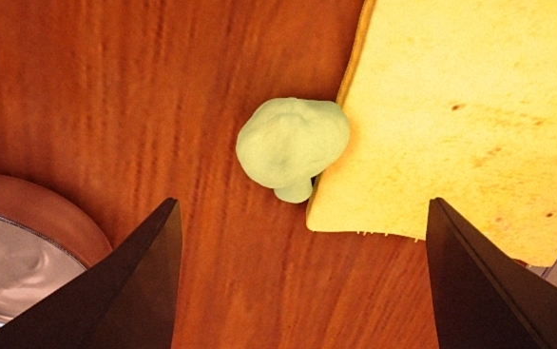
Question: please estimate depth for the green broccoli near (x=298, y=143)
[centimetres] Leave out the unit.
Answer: 15.6

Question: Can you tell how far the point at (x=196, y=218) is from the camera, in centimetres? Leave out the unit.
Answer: 20.8

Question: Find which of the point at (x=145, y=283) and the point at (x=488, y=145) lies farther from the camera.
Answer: point at (x=488, y=145)

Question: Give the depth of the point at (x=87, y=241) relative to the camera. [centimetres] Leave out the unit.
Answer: 19.3

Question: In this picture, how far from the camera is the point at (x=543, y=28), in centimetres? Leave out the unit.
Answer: 15.3

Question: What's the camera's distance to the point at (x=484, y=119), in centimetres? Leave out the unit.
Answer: 17.0

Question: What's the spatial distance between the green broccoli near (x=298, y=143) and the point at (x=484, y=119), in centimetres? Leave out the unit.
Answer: 6.4

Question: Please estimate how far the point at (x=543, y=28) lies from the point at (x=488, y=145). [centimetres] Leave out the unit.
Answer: 4.1

